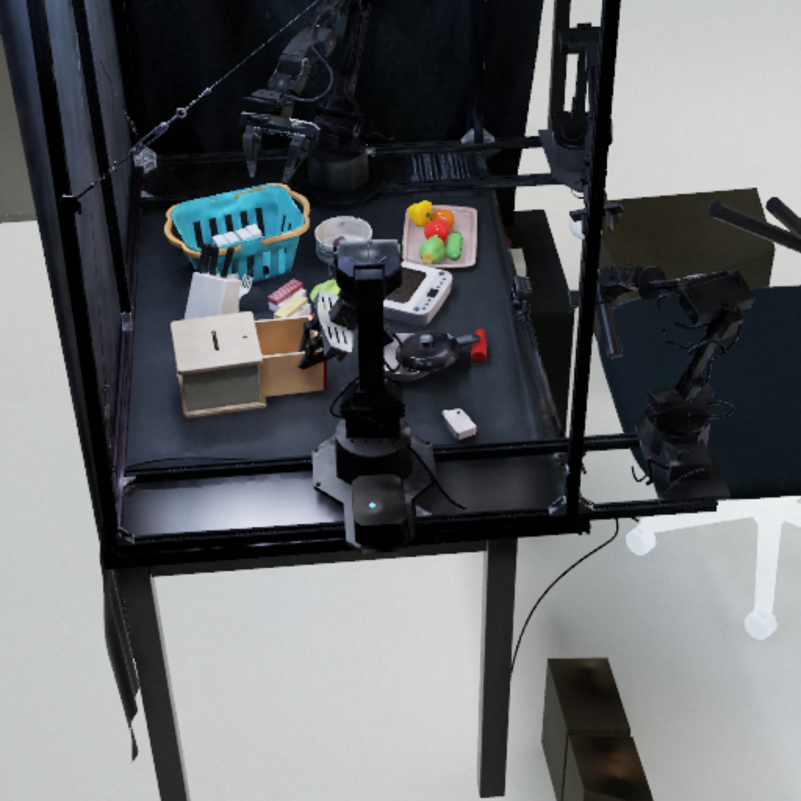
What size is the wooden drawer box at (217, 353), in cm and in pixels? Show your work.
Actual size ≈ 18.0 cm
Opposite edges: (212, 316), (226, 412)
Size in the image = sqrt((226 - 212)^2 + (412 - 316)^2) = 97 px
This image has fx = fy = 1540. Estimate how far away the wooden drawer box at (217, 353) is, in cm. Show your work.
Distance from the camera = focal length * actual size / size in the image = 1540 * 18.0 / 97 = 285.8 cm
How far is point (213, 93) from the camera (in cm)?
332.3
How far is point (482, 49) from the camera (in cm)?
326.9
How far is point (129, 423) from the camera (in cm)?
272.2
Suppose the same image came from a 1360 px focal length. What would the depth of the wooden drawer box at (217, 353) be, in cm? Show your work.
Distance from the camera = focal length * actual size / size in the image = 1360 * 18.0 / 97 = 252.4 cm
